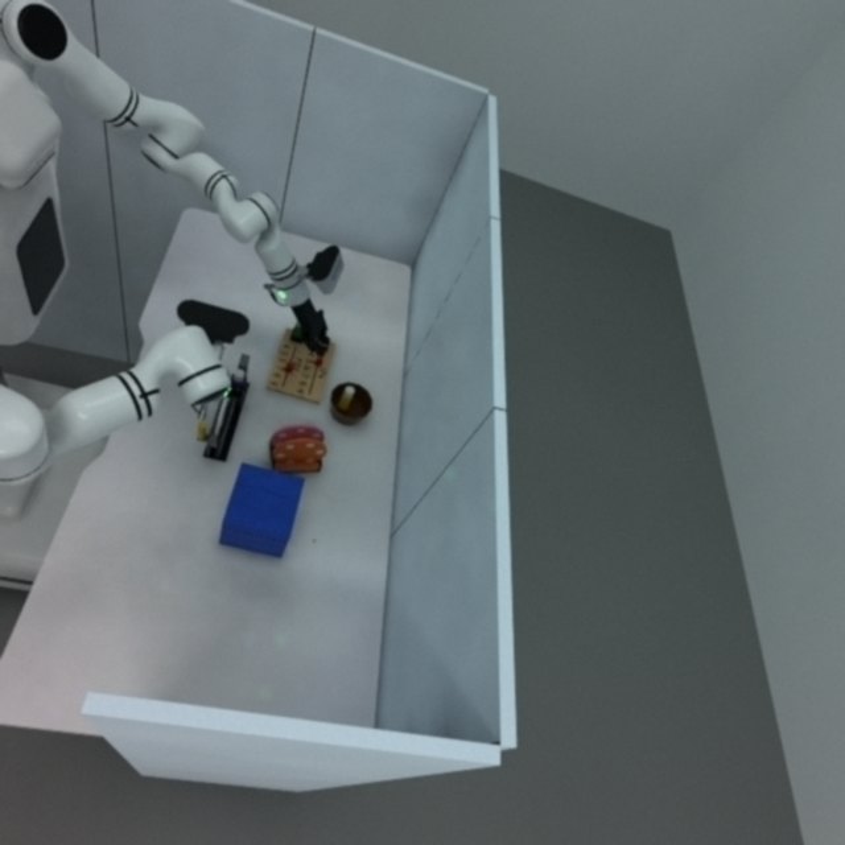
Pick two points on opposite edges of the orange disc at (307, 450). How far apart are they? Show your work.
True size ≈ 10.3 cm
Edge pixels: (273, 450), (327, 450)
Size in the image = 327 - 273 = 54 px
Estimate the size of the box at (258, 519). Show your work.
True size ≈ 15.7 cm
Edge pixels: (250, 551), (271, 470)
Size in the image = √((271 - 250)² + (551 - 470)²) = 84 px
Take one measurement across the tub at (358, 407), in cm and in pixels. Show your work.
True size ≈ 9.7 cm
Edge pixels: (335, 419), (363, 387)
Size in the image = √((363 - 335)² + (419 - 387)²) = 43 px
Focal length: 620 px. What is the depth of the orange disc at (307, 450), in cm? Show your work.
Depth = focal length · true size / size in the image = 620 · 10.3 / 54 = 118.3 cm
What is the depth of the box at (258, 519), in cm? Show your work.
Depth = focal length · true size / size in the image = 620 · 15.7 / 84 = 115.9 cm
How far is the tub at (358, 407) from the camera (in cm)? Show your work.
Depth = focal length · true size / size in the image = 620 · 9.7 / 43 = 139.9 cm
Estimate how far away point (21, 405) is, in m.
0.591
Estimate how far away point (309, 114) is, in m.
1.317
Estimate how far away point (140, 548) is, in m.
1.081
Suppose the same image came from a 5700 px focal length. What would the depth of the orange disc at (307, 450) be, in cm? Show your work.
Depth = focal length · true size / size in the image = 5700 · 10.3 / 54 = 1087.2 cm
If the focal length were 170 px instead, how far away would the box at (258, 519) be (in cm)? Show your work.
Depth = focal length · true size / size in the image = 170 · 15.7 / 84 = 31.8 cm
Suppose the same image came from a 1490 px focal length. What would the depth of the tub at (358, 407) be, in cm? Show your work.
Depth = focal length · true size / size in the image = 1490 · 9.7 / 43 = 336.1 cm
